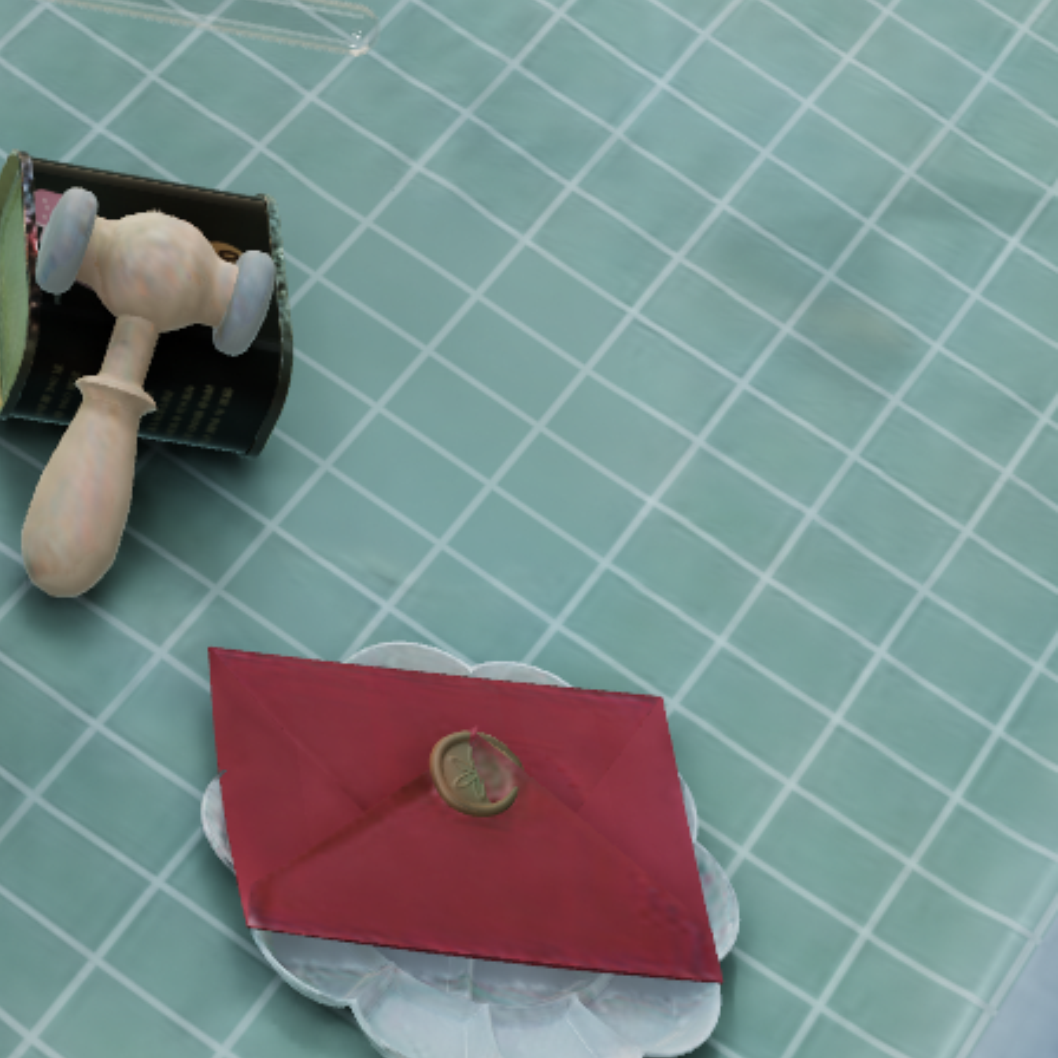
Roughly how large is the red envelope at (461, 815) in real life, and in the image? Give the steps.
True span ≈ 16.1 cm
Endpoints: (220, 789), (691, 841)
Span in the image = √((691 - 220)² + (841 - 789)²) = 474 px
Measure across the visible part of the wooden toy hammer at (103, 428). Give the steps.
True span ≈ 13.0 cm
Endpoints: (48, 595), (173, 217)
Span in the image = √((173 - 48)² + (595 - 217)²) = 398 px
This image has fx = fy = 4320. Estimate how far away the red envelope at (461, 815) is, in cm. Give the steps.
Distance from the camera = focal length · true span / span in the image = 4320 · 16.1 / 474 = 146.7 cm
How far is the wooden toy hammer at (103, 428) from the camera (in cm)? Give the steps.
Distance from the camera = focal length · true span / span in the image = 4320 · 13.0 / 398 = 141.1 cm
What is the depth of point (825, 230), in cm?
164.4
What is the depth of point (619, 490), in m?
1.529
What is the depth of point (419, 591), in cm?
146.8
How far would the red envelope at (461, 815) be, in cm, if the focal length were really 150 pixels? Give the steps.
Distance from the camera = focal length · true span / span in the image = 150 · 16.1 / 474 = 5.1 cm
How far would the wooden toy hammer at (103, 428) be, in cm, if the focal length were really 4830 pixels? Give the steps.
Distance from the camera = focal length · true span / span in the image = 4830 · 13.0 / 398 = 157.8 cm
